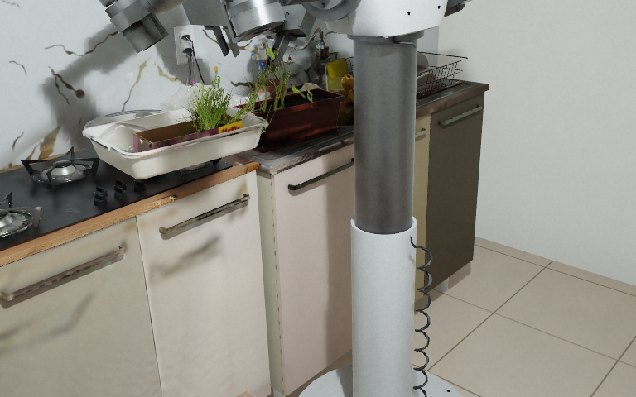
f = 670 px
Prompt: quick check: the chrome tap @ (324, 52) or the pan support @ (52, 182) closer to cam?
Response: The pan support

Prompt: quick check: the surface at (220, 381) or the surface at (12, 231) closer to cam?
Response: The surface at (12, 231)

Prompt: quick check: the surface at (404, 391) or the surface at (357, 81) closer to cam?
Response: The surface at (357, 81)

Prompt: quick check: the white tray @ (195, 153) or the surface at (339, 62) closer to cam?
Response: The white tray @ (195, 153)

